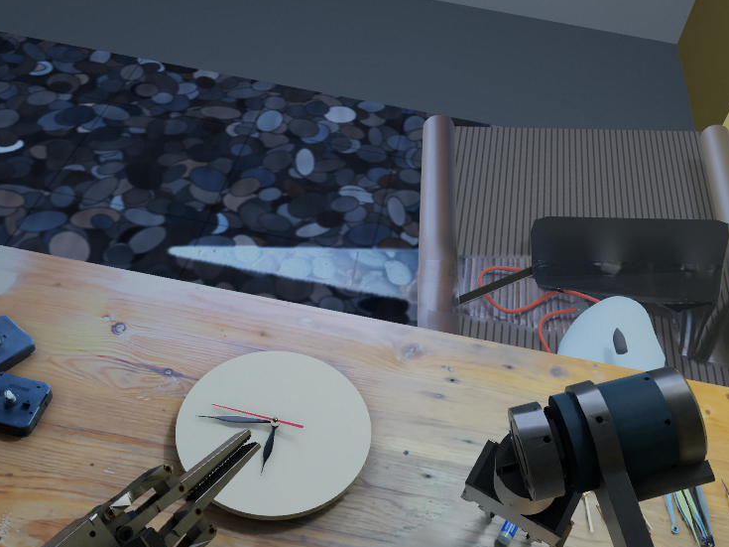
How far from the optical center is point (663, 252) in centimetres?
173.5

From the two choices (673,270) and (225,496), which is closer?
(225,496)

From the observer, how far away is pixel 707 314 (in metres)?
1.68

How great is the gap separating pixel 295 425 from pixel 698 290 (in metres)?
1.15

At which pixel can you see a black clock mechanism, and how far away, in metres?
(8, 411), 0.836 metres

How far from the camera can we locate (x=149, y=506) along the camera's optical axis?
59.6cm

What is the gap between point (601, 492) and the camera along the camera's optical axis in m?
0.47

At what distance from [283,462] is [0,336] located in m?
0.36

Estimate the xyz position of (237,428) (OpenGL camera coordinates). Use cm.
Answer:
(-13.3, -16.3, -84.5)

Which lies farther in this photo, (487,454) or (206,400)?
(206,400)

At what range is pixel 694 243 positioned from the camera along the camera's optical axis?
1.73 metres

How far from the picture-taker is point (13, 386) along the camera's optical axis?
2.816 feet

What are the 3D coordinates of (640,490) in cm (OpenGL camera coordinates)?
(15.8, -12.5, -46.0)

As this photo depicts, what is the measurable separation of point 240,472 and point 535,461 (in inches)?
16.80

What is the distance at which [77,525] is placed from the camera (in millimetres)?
561

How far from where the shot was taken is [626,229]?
1798 mm

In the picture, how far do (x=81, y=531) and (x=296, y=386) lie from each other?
363mm

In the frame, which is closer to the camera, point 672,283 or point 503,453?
point 503,453
